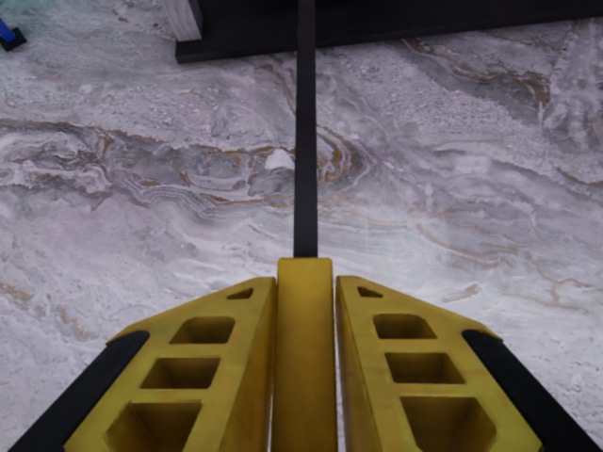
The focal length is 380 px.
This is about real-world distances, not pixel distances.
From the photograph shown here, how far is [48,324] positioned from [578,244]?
33.0cm

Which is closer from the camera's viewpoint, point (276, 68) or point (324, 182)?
point (324, 182)

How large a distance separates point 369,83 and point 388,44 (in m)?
0.04

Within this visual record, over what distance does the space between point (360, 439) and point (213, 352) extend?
2.8 centimetres

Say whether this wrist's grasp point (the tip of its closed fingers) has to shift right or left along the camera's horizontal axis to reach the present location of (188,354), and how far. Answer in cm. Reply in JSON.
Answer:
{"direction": "left", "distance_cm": 2.0}

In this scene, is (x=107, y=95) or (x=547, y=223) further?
(x=107, y=95)

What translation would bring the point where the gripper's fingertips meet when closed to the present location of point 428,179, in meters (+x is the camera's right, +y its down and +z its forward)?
(0.085, -0.047, 0.154)

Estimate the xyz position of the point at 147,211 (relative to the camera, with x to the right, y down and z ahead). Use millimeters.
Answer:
(-107, -10, 261)

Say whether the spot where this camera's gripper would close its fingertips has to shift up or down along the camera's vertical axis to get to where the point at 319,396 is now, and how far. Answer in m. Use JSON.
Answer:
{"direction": "down", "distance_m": 0.021}

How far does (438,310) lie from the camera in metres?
0.07

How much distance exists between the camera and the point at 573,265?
227mm

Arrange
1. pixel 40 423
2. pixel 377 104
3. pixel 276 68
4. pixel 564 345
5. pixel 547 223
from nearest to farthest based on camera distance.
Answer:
pixel 40 423 → pixel 564 345 → pixel 547 223 → pixel 377 104 → pixel 276 68

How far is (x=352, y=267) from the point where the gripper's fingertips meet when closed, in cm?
13.7

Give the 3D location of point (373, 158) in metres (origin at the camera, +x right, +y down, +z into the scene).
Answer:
(0.051, -0.048, 0.266)

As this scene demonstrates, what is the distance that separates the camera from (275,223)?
25.1 cm

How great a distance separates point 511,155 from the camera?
0.26m

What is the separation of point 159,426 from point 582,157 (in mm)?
301

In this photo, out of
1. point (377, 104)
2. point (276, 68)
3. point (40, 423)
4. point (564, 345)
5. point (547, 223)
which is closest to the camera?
point (40, 423)

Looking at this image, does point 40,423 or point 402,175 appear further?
point 402,175

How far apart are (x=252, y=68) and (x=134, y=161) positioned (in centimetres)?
12.1

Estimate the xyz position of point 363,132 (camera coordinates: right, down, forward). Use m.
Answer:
(0.045, -0.069, 0.276)

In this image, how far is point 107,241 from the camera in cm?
25.4

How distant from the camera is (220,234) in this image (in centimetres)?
25.0

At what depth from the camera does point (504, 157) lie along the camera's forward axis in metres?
0.26

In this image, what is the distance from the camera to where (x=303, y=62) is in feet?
0.46

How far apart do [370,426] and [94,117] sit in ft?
1.06

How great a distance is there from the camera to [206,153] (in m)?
0.28
